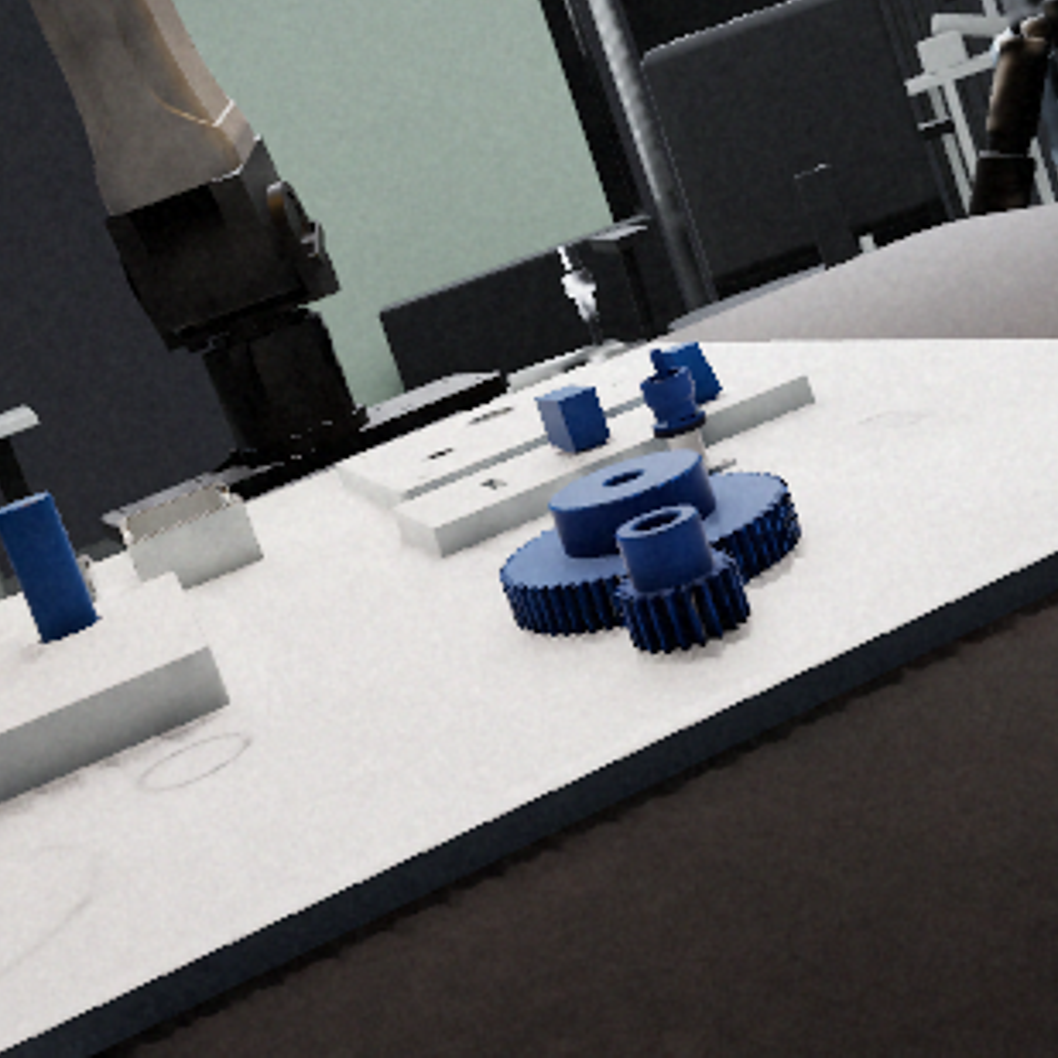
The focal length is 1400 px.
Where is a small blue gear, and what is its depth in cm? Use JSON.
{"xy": [676, 604], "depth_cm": 24.2}
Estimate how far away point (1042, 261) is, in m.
0.52
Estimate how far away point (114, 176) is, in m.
0.61
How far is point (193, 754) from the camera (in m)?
0.28
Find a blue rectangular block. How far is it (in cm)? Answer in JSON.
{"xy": [566, 426], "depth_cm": 39.1}
